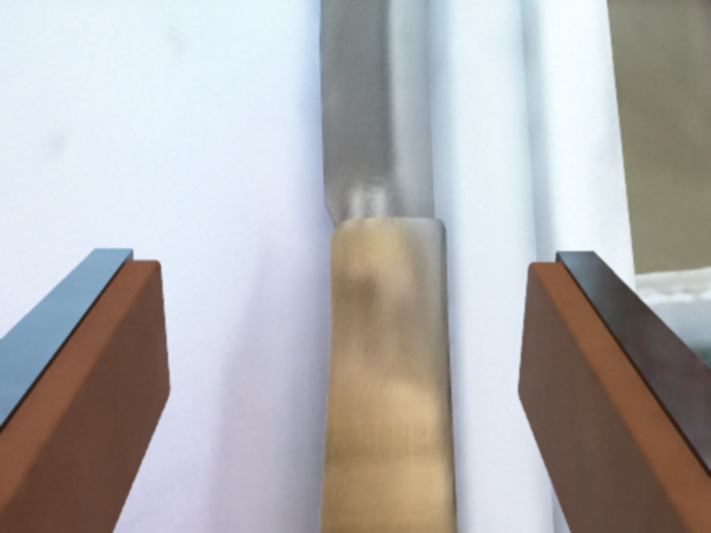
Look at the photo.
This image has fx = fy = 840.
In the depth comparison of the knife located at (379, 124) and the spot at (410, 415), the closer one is the spot at (410, 415).
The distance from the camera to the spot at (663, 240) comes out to 1112 millimetres.
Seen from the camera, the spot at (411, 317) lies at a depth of 154 millimetres.
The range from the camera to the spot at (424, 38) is 184 millimetres.
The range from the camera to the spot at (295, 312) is 171 millimetres.
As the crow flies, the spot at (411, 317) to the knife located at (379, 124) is 46 millimetres.
